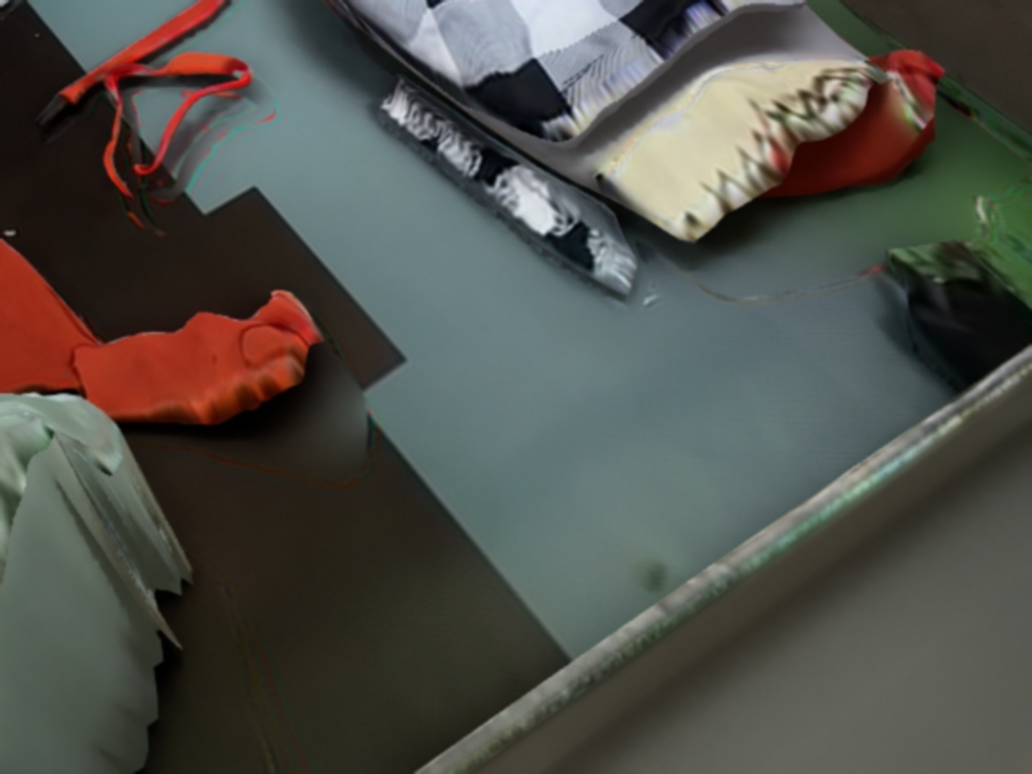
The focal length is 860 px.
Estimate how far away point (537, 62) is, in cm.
29.4
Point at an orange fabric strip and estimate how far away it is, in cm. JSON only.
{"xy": [207, 7], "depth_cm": 33.7}
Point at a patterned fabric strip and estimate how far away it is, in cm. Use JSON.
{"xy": [420, 120], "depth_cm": 30.8}
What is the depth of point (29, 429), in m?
0.183
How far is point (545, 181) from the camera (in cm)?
29.0
